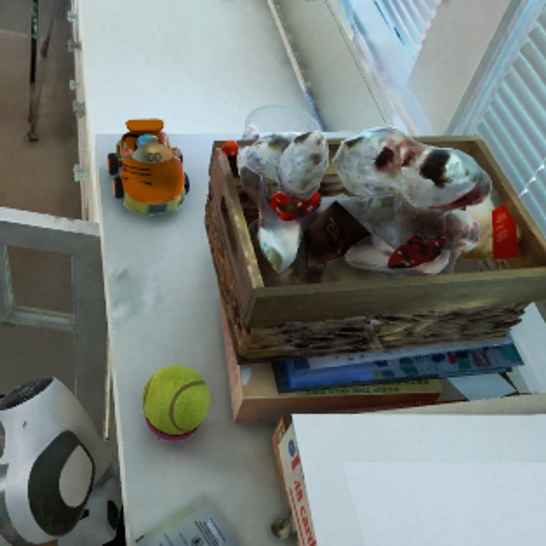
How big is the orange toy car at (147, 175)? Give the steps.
True size ≈ 12.8 cm
Edges: (134, 120), (157, 213)
Size in pixels = √((157 − 134)² + (213 − 120)²) = 96 px
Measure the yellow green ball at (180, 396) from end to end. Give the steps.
True size ≈ 6.2 cm
Edges: (146, 415), (206, 384)
Size in pixels = √((206 − 146)² + (415 − 384)²) = 68 px
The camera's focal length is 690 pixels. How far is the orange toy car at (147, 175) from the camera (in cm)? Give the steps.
Distance from the camera = focal length × true size / size in pixels = 690 × 12.8 / 96 = 92.0 cm
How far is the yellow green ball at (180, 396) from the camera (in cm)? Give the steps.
Distance from the camera = focal length × true size / size in pixels = 690 × 6.2 / 68 = 62.9 cm
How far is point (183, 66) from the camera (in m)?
1.43
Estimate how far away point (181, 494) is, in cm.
64.6
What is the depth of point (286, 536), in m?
0.63
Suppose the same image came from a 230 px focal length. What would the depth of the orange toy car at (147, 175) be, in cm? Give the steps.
Distance from the camera = focal length × true size / size in pixels = 230 × 12.8 / 96 = 30.7 cm
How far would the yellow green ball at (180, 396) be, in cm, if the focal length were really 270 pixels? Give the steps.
Distance from the camera = focal length × true size / size in pixels = 270 × 6.2 / 68 = 24.6 cm
